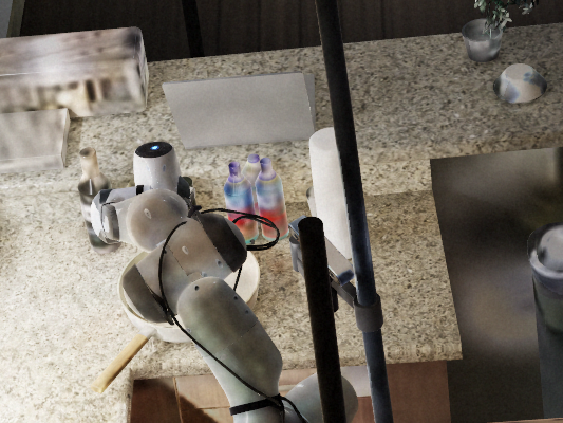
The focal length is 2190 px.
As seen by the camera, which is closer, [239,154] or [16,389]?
[16,389]

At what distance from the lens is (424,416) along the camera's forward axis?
440.8 centimetres

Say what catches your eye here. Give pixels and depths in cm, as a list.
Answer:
- flat carton (29,135): 463.8 cm
- laptop (276,99): 448.4 cm
- plant (481,39): 471.3 cm
- water bottle (240,197): 445.5 cm
- off-white dome (514,91): 460.3 cm
- box (81,76): 465.6 cm

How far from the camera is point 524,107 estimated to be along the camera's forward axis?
459.8 centimetres

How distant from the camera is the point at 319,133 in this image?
433.1 centimetres

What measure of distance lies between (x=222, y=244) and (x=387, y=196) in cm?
108.2

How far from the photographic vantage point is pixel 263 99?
4.483 meters

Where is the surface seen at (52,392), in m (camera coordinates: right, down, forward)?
(-0.445, 0.352, 4.250)

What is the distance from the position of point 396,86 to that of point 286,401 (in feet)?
4.317

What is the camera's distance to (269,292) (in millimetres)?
4411

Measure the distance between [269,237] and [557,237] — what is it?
23.85 inches

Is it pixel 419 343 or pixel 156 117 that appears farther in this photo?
pixel 156 117

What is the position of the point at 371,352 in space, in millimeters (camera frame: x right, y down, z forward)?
(159, 250, 3886)

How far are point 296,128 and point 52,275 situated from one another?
591 mm

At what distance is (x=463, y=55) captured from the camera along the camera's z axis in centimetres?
476.5

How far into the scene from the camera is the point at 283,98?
4.482 metres

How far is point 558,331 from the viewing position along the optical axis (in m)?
4.575

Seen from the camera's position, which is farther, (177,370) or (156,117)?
(156,117)
